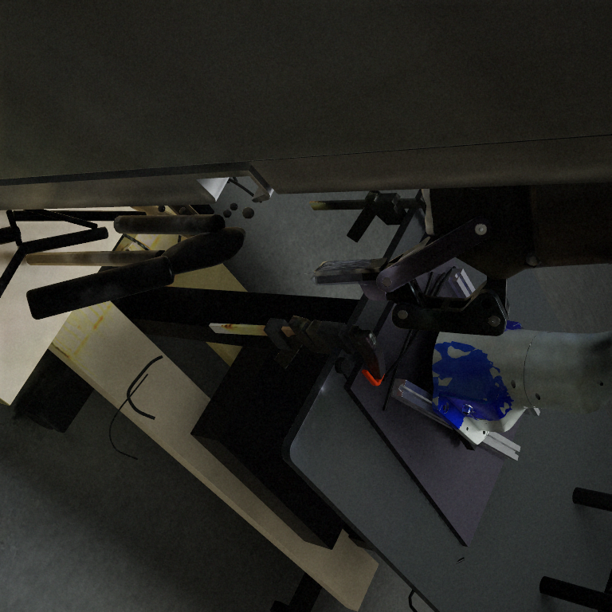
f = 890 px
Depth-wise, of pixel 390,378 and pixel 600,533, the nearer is pixel 390,378.
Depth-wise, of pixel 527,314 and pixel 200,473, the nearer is pixel 527,314.
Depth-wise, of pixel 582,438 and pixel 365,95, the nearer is pixel 365,95.
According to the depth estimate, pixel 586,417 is 6.0 feet from the camera.
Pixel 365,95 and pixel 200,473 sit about 5.4 feet from each other.
